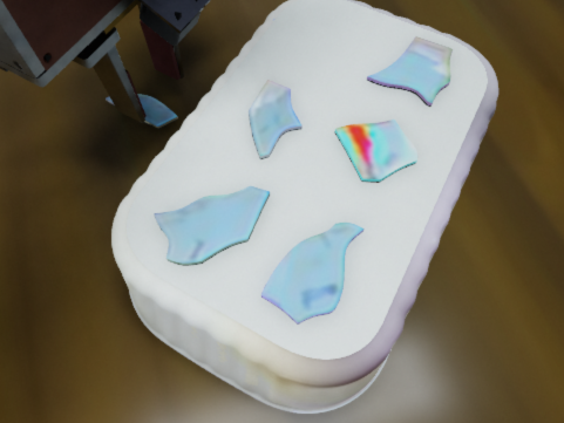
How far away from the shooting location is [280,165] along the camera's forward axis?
0.740 feet

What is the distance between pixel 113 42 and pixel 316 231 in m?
0.146

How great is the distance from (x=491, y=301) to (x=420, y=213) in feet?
0.303

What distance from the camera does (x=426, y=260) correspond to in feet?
0.681

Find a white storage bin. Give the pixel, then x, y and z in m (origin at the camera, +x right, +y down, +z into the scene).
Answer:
(333, 66), at (0.030, -0.084, 0.258)

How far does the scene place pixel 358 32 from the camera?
10.66 inches

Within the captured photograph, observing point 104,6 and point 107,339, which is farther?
point 107,339

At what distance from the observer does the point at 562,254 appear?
28.0 centimetres

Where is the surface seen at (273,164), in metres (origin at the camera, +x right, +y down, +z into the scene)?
(-0.004, -0.024, 0.226)

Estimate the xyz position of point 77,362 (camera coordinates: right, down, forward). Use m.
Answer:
(-0.115, 0.086, 0.239)

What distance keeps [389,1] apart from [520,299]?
0.266 m

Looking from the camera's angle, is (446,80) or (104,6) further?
(446,80)

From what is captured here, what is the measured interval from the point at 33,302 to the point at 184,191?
12.5 centimetres

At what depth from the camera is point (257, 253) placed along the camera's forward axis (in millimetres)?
203

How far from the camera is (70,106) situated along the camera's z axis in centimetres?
32.3

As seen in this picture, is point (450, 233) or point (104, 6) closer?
point (104, 6)

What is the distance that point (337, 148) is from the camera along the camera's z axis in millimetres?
231

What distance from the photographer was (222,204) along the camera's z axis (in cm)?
21.1
